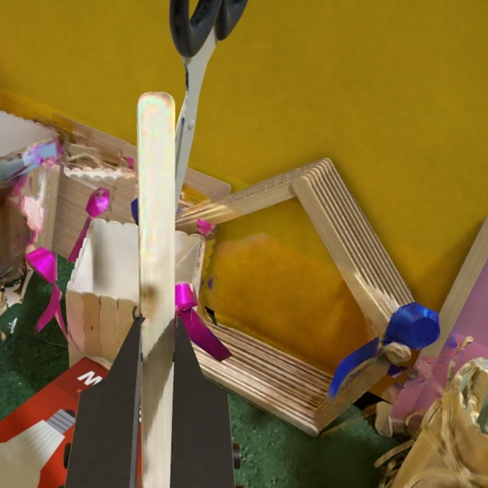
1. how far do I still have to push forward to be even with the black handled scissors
9.7 centimeters.
